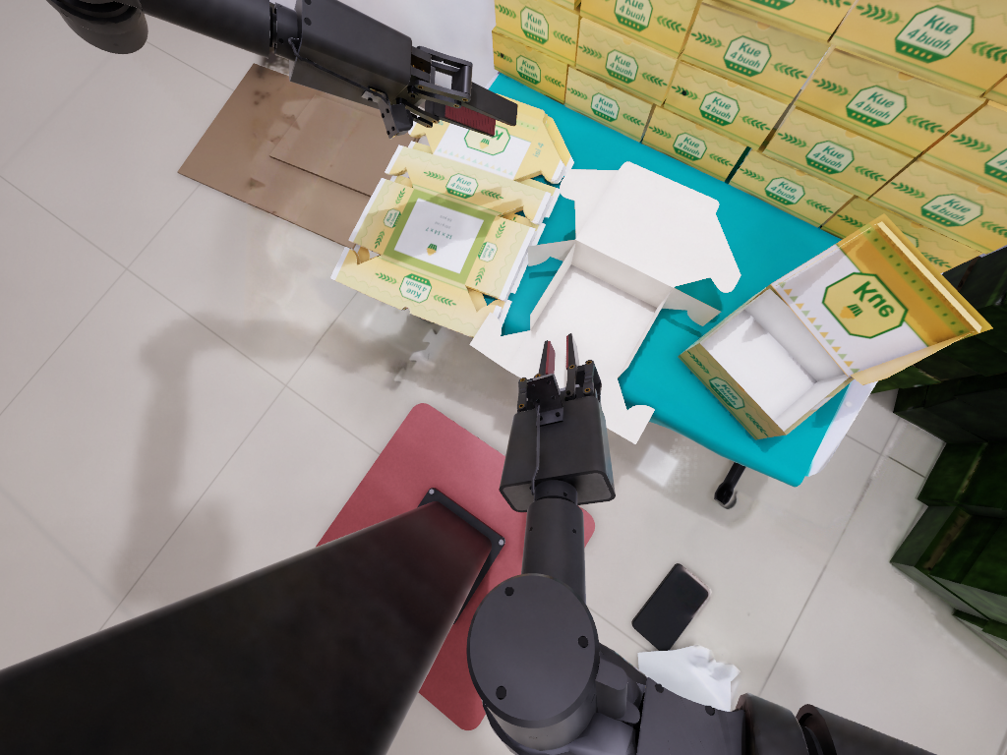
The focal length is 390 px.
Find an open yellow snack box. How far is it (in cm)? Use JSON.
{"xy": [763, 373], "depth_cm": 52.7}
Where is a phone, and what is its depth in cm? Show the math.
Location: (655, 626)
Opposite edges: (647, 640), (695, 576)
Size in pixels = sqrt((695 - 647)^2 + (640 - 576)^2) = 80 px
Actual size ≈ 15.8 cm
Depth = focal length * actual size / size in pixels = 390 * 15.8 / 80 = 77.0 cm
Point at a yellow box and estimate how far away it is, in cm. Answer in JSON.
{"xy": [858, 99], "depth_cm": 42.1}
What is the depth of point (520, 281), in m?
0.585
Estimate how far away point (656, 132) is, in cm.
58.6
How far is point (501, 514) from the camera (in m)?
0.812
